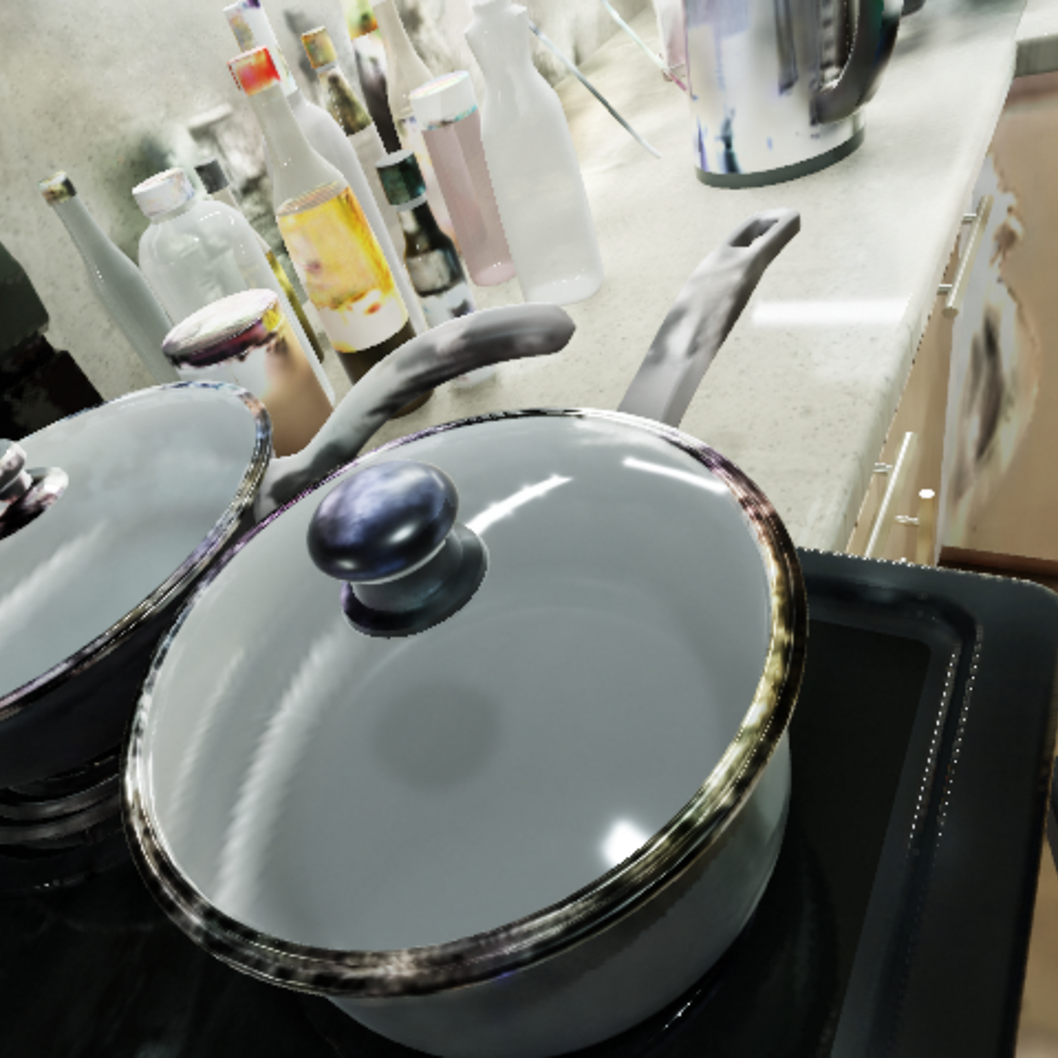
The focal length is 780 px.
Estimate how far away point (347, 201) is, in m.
0.53
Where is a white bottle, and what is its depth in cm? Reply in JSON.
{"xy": [545, 177], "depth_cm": 59.8}
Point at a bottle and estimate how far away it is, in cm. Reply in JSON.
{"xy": [362, 340], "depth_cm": 57.5}
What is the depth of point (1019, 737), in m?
0.23
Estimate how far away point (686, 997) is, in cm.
22.0
